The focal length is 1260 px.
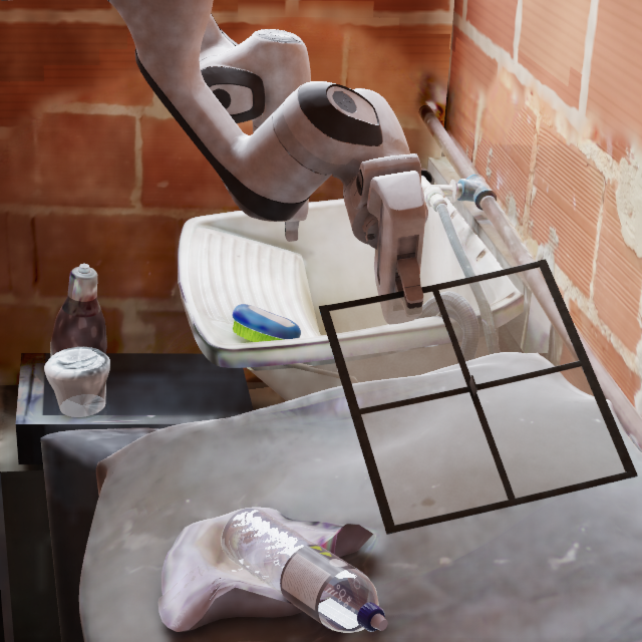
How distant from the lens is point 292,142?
1.376m

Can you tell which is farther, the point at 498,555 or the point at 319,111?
the point at 319,111

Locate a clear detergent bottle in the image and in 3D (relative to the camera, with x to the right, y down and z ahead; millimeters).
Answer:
[258,533], at (-62, 211, 1255)

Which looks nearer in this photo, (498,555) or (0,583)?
(498,555)

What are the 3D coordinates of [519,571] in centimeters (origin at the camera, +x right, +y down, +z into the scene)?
(19.3, 24.4, 122.8)

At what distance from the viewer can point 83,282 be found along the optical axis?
2.231 metres

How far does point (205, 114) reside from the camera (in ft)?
4.658

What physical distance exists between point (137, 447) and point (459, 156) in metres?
0.906

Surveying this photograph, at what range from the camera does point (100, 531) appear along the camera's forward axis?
142.0cm

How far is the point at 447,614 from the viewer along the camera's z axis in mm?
1191

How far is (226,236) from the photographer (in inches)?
88.92

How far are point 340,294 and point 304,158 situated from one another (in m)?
0.988

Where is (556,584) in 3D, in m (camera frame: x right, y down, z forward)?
(0.225, 0.252, 1.206)

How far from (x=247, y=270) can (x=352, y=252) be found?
10.29 inches

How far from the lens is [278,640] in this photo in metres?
1.203

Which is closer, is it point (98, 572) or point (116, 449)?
point (98, 572)

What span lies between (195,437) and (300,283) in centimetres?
75.9

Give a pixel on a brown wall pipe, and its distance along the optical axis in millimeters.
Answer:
[485, 202], 2053 millimeters

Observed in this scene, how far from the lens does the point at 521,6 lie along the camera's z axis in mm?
1964
